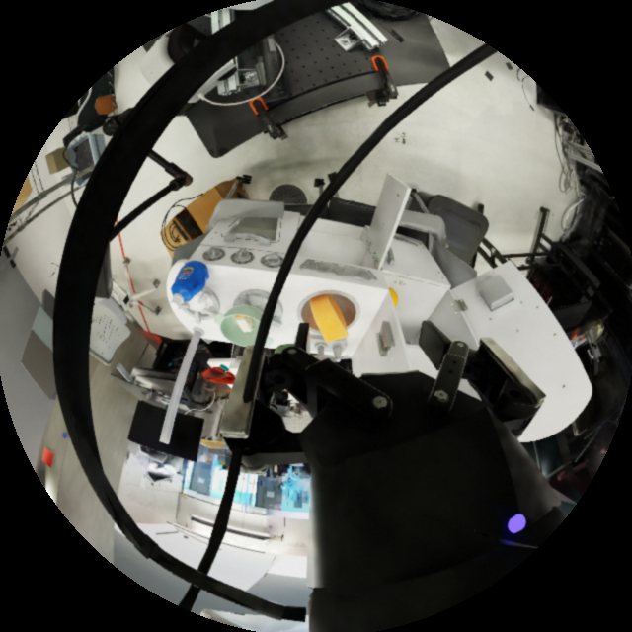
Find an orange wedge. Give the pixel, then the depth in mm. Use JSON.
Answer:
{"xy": [324, 316], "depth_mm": 511}

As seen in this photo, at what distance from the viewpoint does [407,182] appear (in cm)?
104.3

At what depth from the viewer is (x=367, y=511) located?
32mm

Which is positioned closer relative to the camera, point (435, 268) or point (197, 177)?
point (435, 268)

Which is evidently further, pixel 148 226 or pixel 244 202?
pixel 148 226

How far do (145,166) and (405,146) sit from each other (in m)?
1.58

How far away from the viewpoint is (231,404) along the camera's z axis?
0.07 m

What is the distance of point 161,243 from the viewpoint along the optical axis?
4.375ft

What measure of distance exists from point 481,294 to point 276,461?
2.261ft

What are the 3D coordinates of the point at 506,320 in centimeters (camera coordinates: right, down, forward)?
(51.2, 1.2, 44.3)

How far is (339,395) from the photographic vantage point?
0.270ft

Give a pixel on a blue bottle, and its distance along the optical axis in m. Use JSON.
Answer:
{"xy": [193, 284], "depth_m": 0.404}

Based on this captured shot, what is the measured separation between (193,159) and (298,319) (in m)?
1.20

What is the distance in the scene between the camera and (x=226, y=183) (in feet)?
2.98

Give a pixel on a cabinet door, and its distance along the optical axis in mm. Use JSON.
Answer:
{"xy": [395, 201], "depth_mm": 476}

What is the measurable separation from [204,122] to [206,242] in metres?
0.32

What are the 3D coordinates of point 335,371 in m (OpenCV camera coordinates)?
(0.008, 0.024, 0.091)

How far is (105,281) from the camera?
7.92 inches

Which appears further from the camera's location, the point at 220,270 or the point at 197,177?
the point at 197,177

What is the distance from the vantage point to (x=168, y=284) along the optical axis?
493 mm
